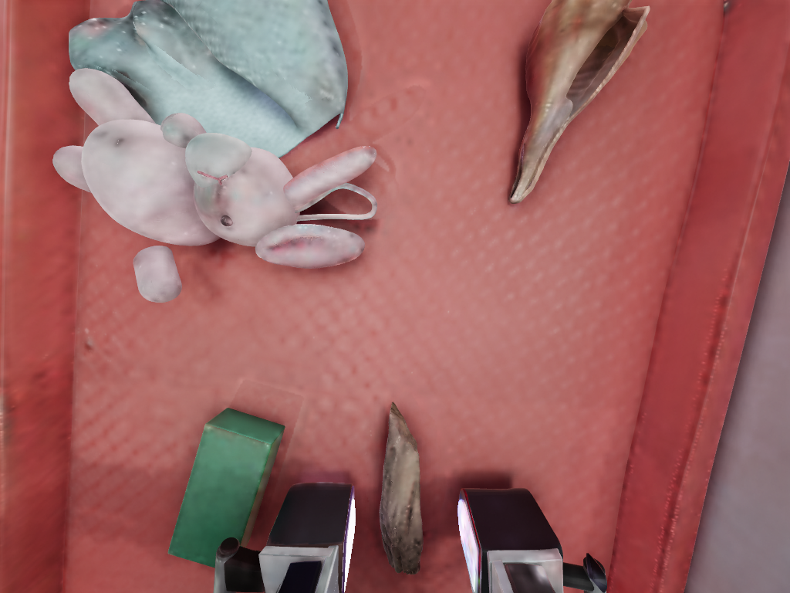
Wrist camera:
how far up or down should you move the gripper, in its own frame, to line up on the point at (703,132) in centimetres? 16.6 centimetres up.
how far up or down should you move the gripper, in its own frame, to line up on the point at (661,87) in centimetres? 18.4 centimetres up.
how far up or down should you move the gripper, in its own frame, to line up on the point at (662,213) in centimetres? 13.1 centimetres up.
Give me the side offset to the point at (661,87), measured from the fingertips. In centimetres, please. 10.9 centimetres right.
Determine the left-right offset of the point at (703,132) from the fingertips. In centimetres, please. 12.9 centimetres right.
